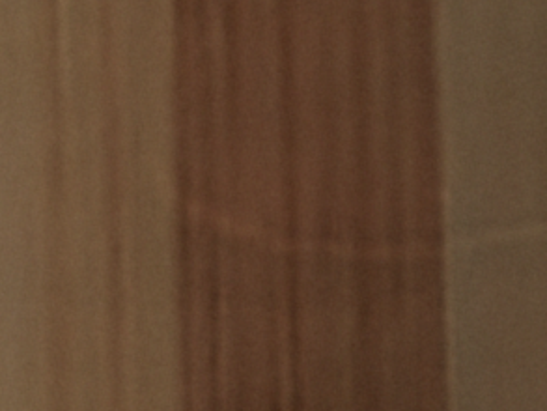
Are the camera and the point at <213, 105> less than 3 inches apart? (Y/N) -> N
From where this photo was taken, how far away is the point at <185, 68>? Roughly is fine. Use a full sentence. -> Along the camera's viewing axis, the point at <185, 68> is 6 inches out.
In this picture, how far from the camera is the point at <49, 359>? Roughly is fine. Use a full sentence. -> The distance from the camera to the point at <49, 359> comes out to 6 inches.
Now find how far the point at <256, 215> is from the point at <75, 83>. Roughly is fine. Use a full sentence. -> The vector from the point at <75, 83> to the point at <256, 215> has a length of 1 inch.
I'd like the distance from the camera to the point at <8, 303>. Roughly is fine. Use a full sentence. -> The z-distance from the camera to the point at <8, 303> is 6 inches.
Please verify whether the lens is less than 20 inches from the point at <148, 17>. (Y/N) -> Y
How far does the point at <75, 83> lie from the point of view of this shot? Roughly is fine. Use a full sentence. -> Seen from the camera, the point at <75, 83> lies at a depth of 6 inches.
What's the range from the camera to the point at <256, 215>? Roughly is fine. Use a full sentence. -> From the viewpoint of this photo, the point at <256, 215> is 6 inches away.
